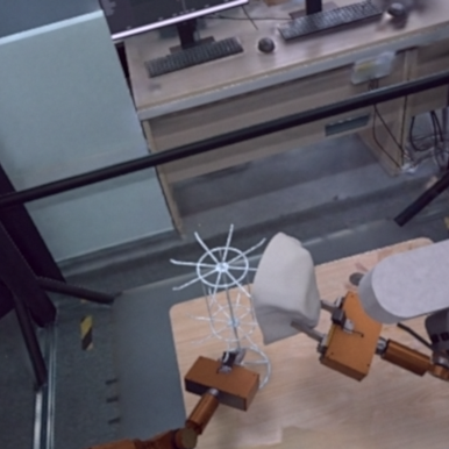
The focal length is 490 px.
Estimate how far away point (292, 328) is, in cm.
101.2
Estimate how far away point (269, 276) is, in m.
0.919
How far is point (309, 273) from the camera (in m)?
0.931
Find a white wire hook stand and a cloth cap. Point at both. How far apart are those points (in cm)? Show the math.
White wire hook stand: at (235, 322), depth ~ 112.2 cm
Cloth cap: at (279, 277), depth ~ 91.5 cm
Gap across the image ~ 13.5 cm
Depth gap = 112.2 - 91.5 = 20.7 cm
Straight-line distance = sqrt(gap across the image**2 + depth gap**2) = sqrt(13.5**2 + 20.7**2) = 24.7 cm
